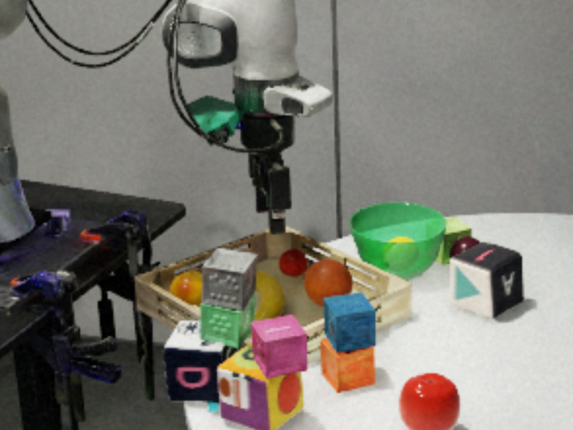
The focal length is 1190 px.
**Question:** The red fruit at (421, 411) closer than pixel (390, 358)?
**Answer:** yes

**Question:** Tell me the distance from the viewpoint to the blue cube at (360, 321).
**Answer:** about 1.53 m

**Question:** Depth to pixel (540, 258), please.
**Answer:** about 1.89 m

